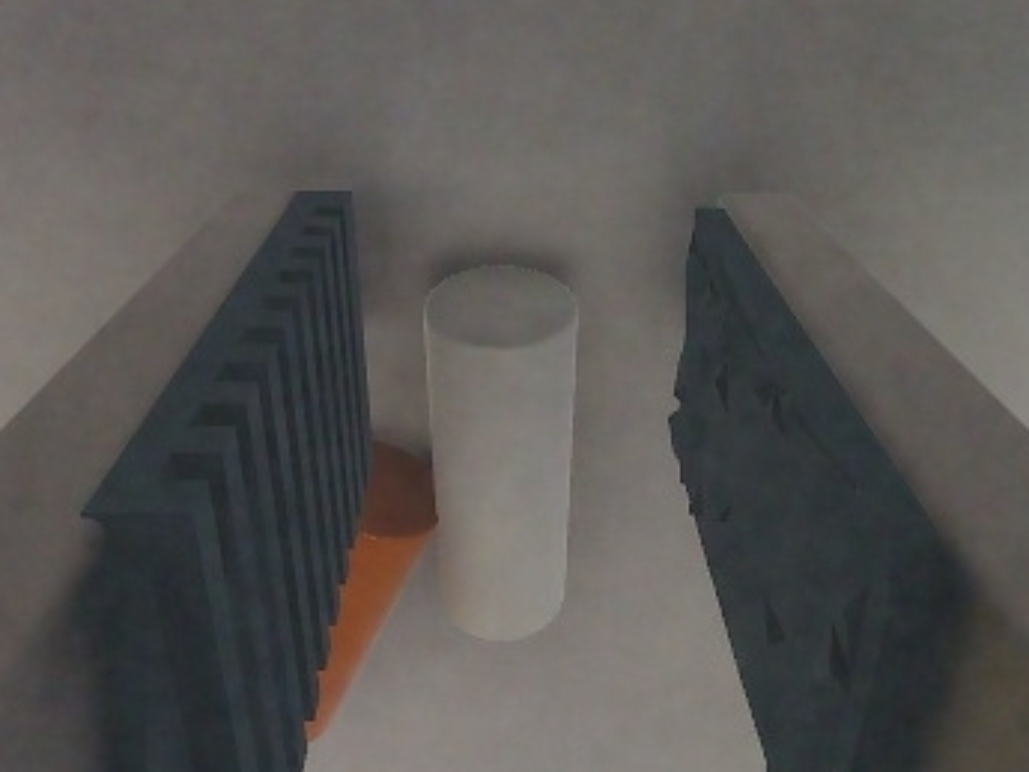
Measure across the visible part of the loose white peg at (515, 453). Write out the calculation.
Actual span: about 1.3 cm
Endpoints: (433, 453), (569, 453)
Apparent span = 569 - 433 = 136 px
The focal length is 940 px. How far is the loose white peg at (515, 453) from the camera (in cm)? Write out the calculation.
Depth = focal length * actual span / apparent span = 940 * 1.3 / 136 = 9.0 cm
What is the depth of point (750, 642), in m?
0.055
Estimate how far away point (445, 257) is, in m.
0.093
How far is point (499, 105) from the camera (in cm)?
8.4
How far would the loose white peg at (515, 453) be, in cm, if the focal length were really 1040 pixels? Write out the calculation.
Depth = focal length * actual span / apparent span = 1040 * 1.3 / 136 = 9.9 cm
